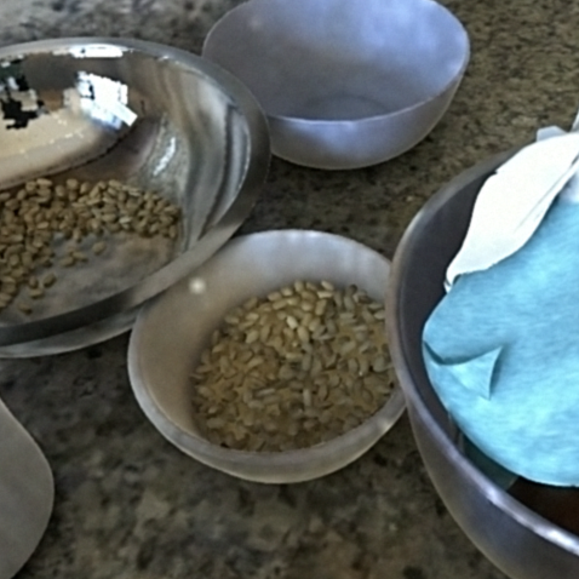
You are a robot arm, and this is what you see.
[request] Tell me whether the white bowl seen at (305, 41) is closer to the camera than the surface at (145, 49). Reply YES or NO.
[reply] NO.
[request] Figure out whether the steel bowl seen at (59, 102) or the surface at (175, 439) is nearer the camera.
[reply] The closer one is the surface at (175, 439).
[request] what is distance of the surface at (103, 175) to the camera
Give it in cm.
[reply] That's 53.0 cm.
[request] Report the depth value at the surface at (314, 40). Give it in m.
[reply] Depth: 0.580 m.
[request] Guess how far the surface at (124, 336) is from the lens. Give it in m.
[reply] I'd say 0.446 m.
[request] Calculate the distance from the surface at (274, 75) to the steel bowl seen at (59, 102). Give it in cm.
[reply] Approximately 14.4 cm.
